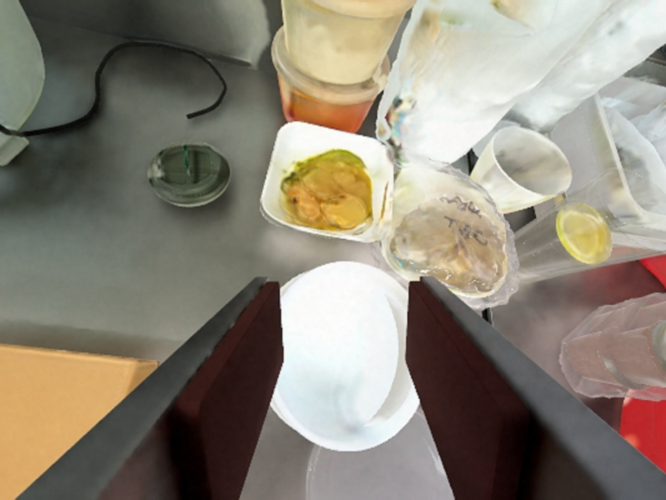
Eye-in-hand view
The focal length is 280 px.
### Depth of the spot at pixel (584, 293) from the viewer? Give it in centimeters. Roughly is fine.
38 centimetres

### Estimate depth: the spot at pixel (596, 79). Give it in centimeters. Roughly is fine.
31 centimetres

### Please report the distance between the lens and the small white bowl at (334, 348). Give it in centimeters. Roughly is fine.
20 centimetres

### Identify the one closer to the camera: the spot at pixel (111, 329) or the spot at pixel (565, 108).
the spot at pixel (111, 329)

